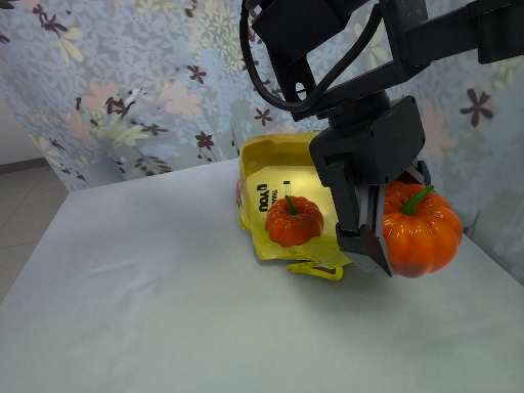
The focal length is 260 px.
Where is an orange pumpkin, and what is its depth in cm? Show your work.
Location: (425, 234)
Edges: (419, 277), (425, 187)
Size in the image = sqrt((425 - 419)^2 + (277 - 187)^2) = 90 px
Actual size ≈ 7.2 cm
Depth = focal length * actual size / size in the image = 260 * 7.2 / 90 = 20.8 cm
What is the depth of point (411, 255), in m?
0.195
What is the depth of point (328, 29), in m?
0.175
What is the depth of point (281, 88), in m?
0.218
